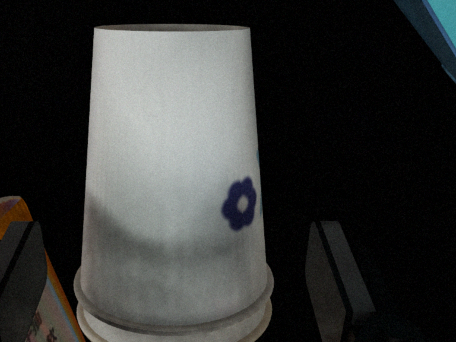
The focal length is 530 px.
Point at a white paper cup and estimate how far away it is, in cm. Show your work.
Position in the image: (157, 79)
Opposite edges: (173, 23), (173, 335)
Size in pixels = 335 - 23 = 312 px
Real size ≈ 9.4 cm
Distance = focal length * real size / size in pixels = 530 * 9.4 / 312 = 16.0 cm
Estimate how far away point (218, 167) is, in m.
0.16
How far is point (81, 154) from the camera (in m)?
0.22
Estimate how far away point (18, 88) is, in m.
0.21
